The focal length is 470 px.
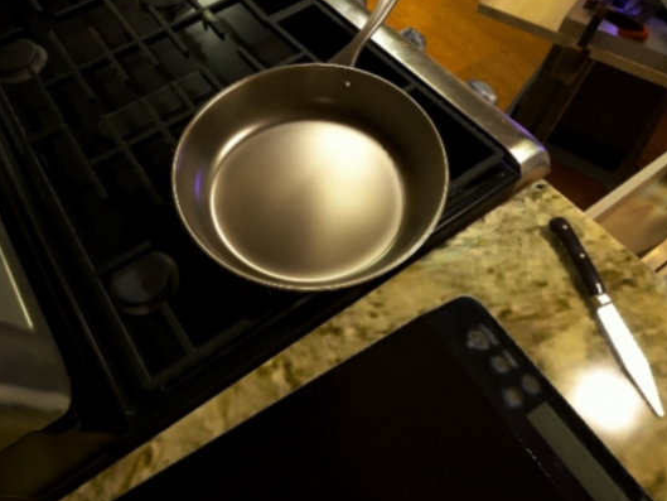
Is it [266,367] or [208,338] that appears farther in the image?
[208,338]

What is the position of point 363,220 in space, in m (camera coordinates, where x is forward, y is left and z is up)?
(0.488, -0.029, 0.031)

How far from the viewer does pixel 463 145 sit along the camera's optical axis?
56.5 cm

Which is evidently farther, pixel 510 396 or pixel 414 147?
pixel 414 147

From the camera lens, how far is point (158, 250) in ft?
1.718

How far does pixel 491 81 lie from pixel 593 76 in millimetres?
367

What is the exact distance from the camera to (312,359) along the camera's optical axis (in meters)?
0.448

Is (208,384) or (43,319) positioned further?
(208,384)

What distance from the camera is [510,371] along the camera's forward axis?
40.0cm

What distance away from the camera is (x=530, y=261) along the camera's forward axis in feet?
1.657

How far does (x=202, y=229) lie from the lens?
459mm

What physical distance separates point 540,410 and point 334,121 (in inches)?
13.93

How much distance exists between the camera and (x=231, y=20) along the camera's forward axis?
71.9 centimetres

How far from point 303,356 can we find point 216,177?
214 millimetres

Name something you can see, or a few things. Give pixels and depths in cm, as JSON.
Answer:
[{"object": "stove grate", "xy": [156, 37], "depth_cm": 63.3}, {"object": "frying pan", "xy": [270, 200], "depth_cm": 49.6}, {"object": "paring knife", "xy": [590, 284], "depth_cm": 48.0}]

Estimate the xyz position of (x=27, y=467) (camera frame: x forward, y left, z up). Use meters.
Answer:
(0.321, 0.221, -0.157)

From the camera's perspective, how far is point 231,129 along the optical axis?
0.526 m

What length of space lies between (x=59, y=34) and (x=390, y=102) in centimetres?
55.6
